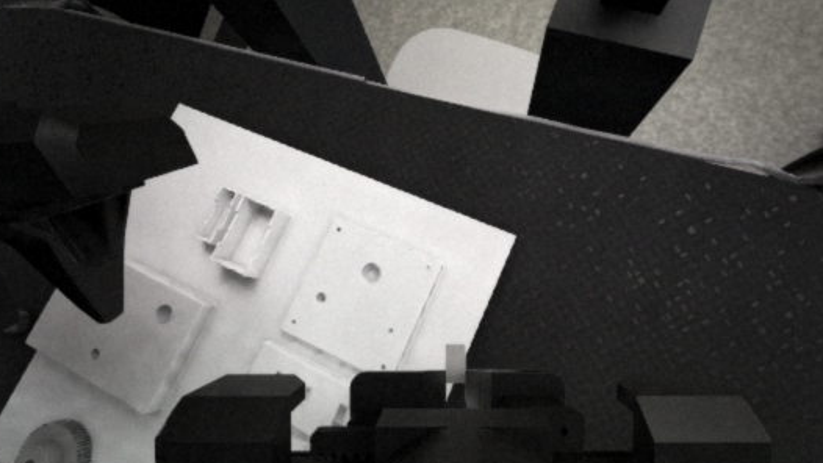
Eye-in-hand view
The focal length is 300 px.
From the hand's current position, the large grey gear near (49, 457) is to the left.
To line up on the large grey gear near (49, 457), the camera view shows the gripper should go down.
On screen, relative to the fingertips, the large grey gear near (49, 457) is lower.
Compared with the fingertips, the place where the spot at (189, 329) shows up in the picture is higher.
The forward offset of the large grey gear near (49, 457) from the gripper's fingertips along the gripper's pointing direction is 6.6cm.
